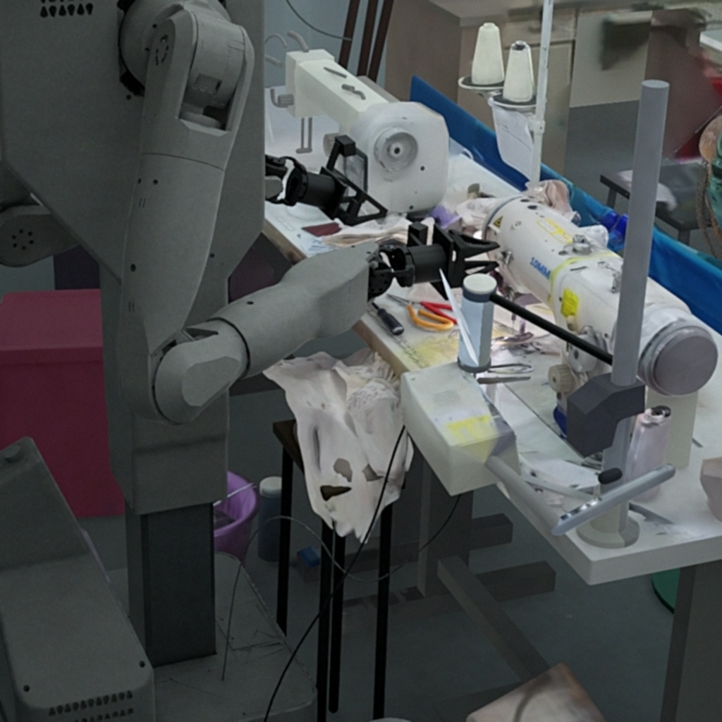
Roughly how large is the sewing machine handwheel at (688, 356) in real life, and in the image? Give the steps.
Real size: about 9.8 cm
Opposite edges: (658, 387), (709, 336)
Size in the image = sqrt((709 - 658)^2 + (387 - 336)^2) = 72 px
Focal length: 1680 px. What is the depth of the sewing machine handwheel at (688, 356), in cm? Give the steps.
Distance from the camera = focal length * real size / size in the image = 1680 * 9.8 / 72 = 228.7 cm
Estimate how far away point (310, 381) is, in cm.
281.8
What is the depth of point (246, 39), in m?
2.210
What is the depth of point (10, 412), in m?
3.547
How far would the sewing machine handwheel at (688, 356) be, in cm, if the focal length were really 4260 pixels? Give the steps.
Distance from the camera = focal length * real size / size in the image = 4260 * 9.8 / 72 = 579.8 cm
